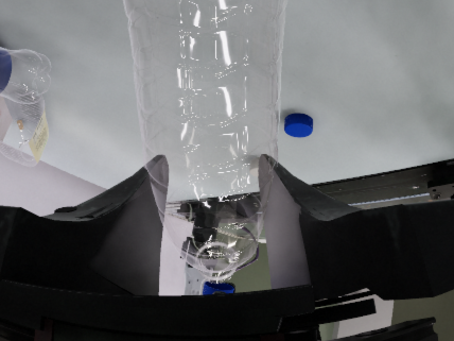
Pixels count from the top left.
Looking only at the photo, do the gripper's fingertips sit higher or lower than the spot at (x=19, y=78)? lower
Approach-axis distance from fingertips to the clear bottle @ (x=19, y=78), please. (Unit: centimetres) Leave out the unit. 10.0
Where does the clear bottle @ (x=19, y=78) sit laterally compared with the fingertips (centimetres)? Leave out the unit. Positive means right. -18.9
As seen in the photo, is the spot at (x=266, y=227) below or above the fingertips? below
